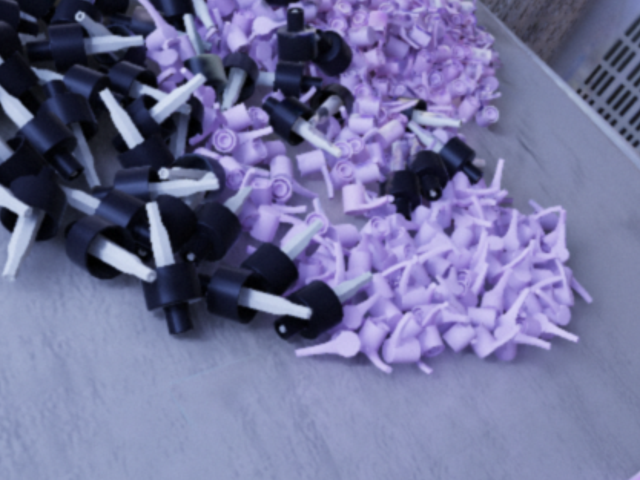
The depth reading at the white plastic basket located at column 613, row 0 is 1734 millimetres.
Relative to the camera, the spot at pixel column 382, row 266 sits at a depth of 573 millimetres.
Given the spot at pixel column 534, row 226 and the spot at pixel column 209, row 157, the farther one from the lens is the spot at pixel column 534, row 226.
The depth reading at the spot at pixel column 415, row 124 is 686 millimetres.
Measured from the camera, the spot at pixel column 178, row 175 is 505 millimetres away.
